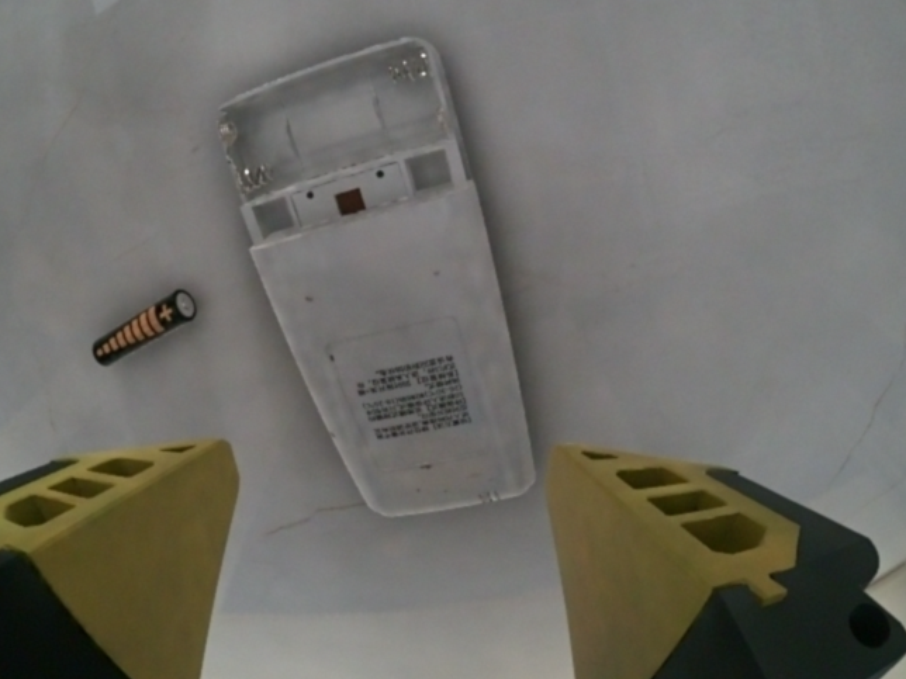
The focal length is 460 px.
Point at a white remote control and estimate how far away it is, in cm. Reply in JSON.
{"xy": [335, 139], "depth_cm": 9.9}
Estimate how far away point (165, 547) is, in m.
0.07
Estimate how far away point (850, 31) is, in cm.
7.8
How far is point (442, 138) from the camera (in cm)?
9.6
